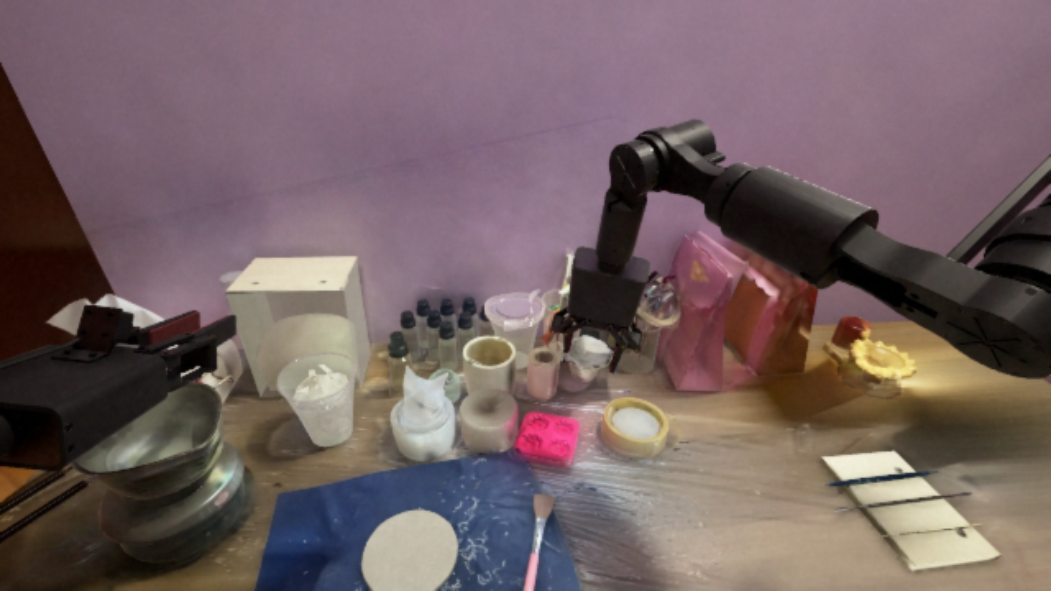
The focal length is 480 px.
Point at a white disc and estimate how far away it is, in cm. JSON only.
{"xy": [403, 544], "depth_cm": 52.8}
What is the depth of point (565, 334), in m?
0.72
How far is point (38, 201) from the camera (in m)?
0.68
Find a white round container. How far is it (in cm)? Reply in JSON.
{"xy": [427, 401], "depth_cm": 63.9}
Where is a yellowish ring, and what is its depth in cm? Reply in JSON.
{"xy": [634, 448], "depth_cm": 63.9}
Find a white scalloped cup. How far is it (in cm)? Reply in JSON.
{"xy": [580, 360], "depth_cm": 73.4}
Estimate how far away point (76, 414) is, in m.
0.30
